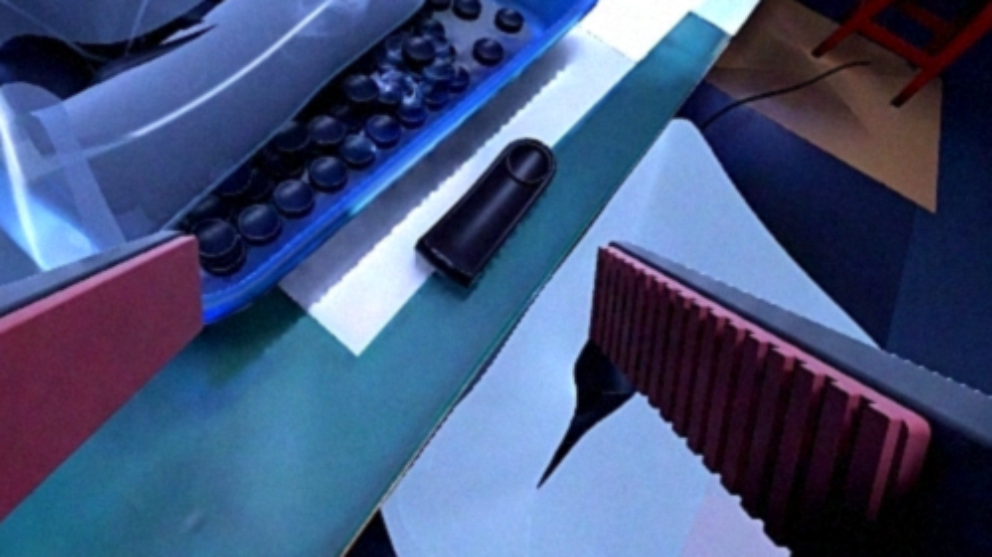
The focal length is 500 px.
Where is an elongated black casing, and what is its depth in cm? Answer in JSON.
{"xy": [517, 174], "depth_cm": 21.9}
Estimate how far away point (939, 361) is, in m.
1.18
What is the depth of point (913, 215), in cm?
143.1
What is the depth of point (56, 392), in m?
0.06
